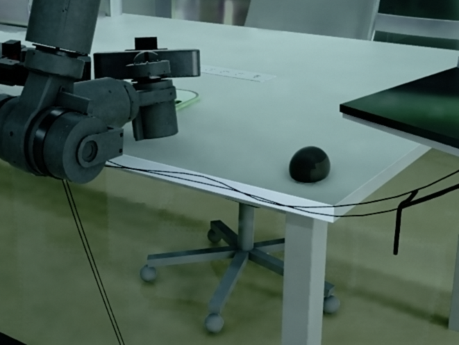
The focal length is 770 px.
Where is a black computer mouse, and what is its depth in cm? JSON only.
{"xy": [305, 160], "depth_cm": 114.0}
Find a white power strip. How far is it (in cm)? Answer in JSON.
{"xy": [204, 69], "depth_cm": 184.6}
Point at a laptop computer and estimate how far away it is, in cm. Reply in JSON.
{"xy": [416, 110], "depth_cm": 91.2}
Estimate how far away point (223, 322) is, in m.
2.132
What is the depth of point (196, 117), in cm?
146.3
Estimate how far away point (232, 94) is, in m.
1.625
